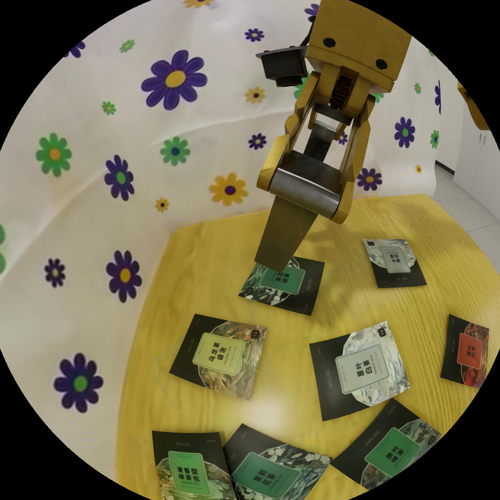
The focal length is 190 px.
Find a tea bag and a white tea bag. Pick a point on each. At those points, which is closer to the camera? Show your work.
Tea bag: at (276, 290), depth: about 20.7 cm
White tea bag: at (371, 364), depth: about 12.0 cm
Comparison: 12.0 < 20.7
Answer: white tea bag
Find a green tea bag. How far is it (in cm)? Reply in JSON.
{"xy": [389, 405], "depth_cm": 8.5}
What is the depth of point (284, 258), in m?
0.12
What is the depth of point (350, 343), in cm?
14.3
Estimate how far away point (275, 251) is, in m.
0.11
